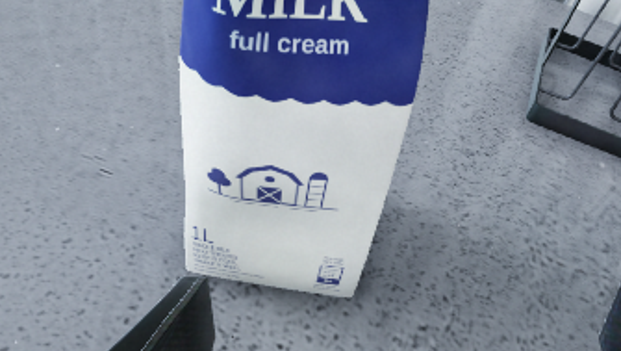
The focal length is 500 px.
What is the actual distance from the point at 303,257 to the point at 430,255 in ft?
0.253

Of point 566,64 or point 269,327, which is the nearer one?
point 269,327

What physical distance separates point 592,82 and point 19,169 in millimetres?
396

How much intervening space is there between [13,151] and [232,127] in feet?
0.532

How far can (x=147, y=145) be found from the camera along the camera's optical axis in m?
0.271

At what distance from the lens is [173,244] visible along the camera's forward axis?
9.07 inches

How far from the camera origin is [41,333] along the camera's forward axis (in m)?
0.196

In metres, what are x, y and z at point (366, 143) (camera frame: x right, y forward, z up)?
(0.018, 0.152, 0.009)

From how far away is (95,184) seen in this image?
0.249 metres

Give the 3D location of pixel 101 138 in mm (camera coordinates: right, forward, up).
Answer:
(-104, 271, 18)

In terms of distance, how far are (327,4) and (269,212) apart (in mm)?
80

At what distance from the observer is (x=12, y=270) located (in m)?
0.213

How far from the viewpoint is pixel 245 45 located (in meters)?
0.126

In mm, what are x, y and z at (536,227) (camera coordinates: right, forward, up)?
(128, 266, -29)

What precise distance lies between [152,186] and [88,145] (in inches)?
1.65

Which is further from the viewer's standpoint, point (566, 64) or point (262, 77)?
point (566, 64)

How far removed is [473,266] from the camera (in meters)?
0.241

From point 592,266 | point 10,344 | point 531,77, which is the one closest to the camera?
point 10,344

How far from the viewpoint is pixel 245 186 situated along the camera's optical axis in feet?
0.549

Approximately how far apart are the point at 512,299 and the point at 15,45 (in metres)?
0.308

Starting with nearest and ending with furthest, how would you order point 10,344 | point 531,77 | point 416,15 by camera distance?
point 416,15 → point 10,344 → point 531,77

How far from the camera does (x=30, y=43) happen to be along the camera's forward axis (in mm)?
317
